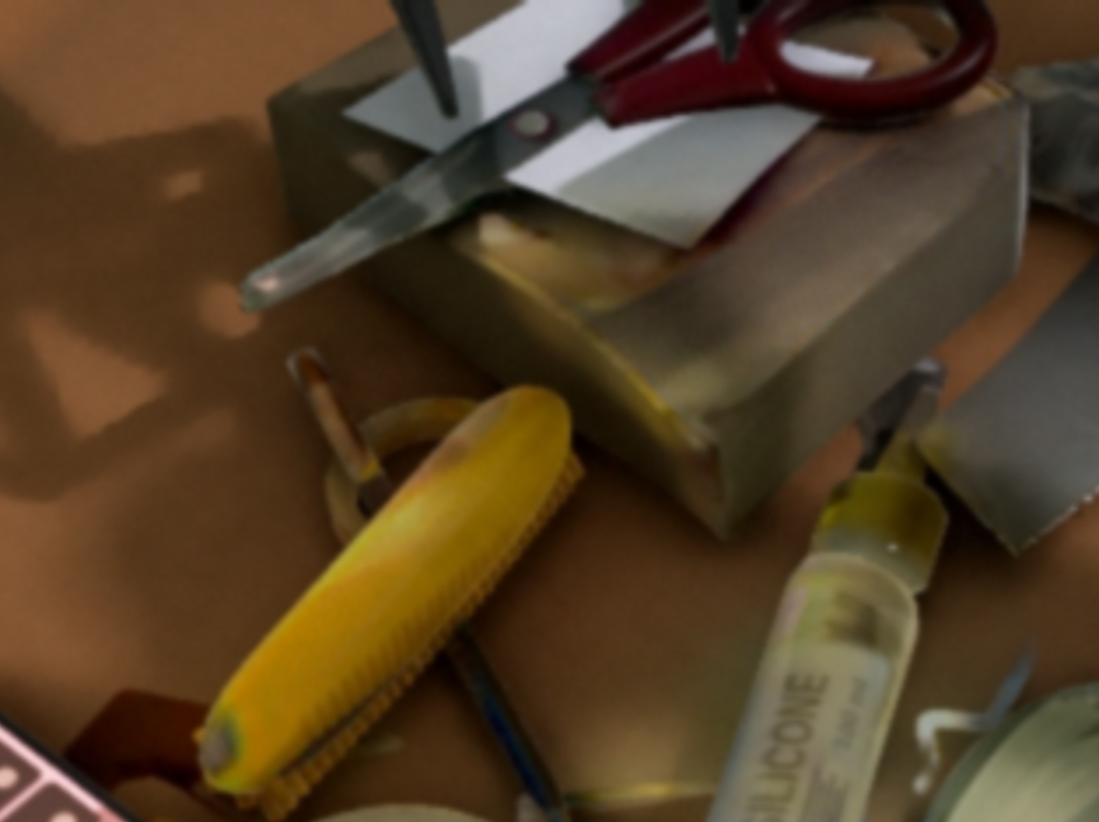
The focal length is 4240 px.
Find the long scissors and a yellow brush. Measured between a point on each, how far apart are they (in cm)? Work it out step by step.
Long scissors: pixel (694, 85), depth ≈ 102.6 cm
Yellow brush: pixel (348, 648), depth ≈ 93.9 cm
Offset in the image plane ≈ 15.5 cm
Depth offset = 102.6 - 93.9 = 8.7 cm
Total distance = √(offset in the image plane² + depth offset²) = √(15.5² + 8.7²) = 17.8 cm
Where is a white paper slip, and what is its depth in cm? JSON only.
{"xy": [722, 155], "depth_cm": 101.0}
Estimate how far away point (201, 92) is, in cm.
110.1
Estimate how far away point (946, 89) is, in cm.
102.3
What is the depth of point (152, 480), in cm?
101.9
